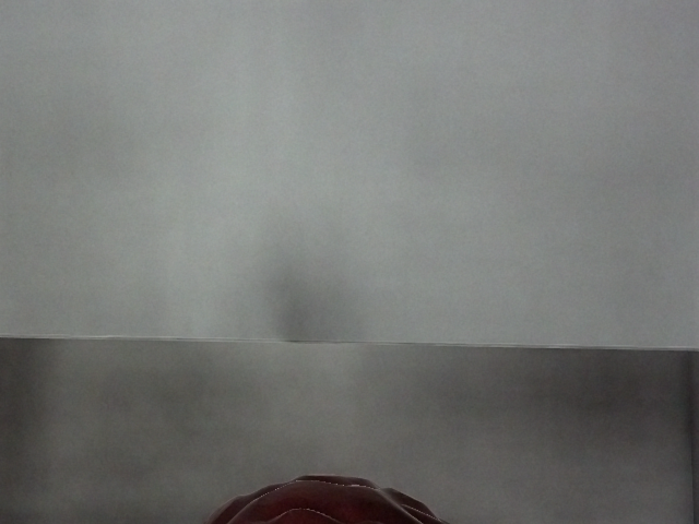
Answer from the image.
Report the depth value at the spot at (397, 138). (Unit: centimetres)
The spot at (397, 138) sits about 21.1 cm away.

what is distance between the spot at (209, 32) and the spot at (198, 26)
(Unit: centimetres)
It comes to 0.4 cm.

Depth of the spot at (194, 58) from the viewer? (Unit: centimetres)
Estimated at 21.4 cm.

